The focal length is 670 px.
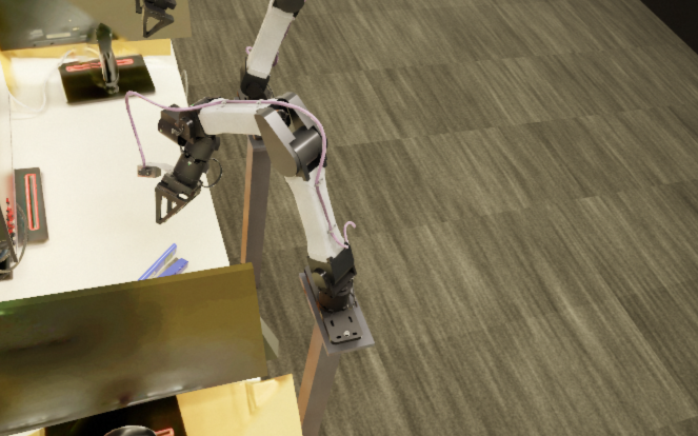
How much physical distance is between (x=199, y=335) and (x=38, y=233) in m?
0.604

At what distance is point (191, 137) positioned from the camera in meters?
1.322

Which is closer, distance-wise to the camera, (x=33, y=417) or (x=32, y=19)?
(x=33, y=417)

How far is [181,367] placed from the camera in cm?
109.4

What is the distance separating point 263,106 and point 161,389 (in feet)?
1.688

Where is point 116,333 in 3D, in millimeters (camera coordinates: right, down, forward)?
(-341, 169, 981)

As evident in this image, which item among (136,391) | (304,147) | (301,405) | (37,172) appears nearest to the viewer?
(136,391)

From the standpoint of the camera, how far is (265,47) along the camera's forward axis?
1615mm

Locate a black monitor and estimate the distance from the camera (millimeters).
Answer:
[28,372], 975 millimeters

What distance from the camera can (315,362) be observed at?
1575 millimetres

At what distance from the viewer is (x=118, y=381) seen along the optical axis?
3.489ft

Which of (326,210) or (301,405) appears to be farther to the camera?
(301,405)

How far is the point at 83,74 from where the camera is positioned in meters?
1.824

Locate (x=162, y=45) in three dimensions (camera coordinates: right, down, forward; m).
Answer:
(-0.532, -0.490, 1.924)

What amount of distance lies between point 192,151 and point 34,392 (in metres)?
0.561

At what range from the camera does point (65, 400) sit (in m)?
1.048

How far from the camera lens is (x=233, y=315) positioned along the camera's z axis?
3.438ft

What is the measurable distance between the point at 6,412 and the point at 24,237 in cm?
51.0
